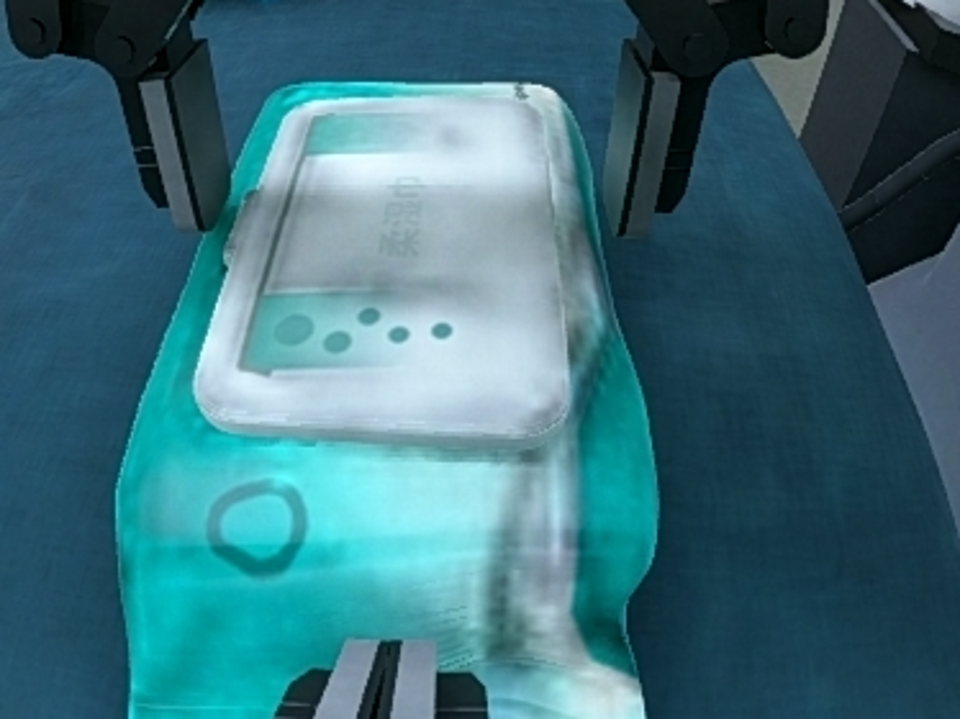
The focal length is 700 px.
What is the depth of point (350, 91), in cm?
18.8
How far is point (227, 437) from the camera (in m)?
0.114
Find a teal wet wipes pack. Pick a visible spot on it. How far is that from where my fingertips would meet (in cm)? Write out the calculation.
Where the fingertips would meet: at (391, 715), depth ~ 9.6 cm
Teal wet wipes pack: at (435, 381), depth ~ 11.6 cm
Forward = object depth - fingertip depth = 11.6 - 9.6 = 2.0 cm
Right of the fingertips ~ 0.6 cm
Down from the fingertips ~ -5.0 cm
Distance = sqrt(forward**2 + right**2 + down**2) = sqrt(2.0**2 + 0.6**2 + (-5.0)**2) = 5.4 cm
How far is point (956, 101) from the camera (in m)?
0.364
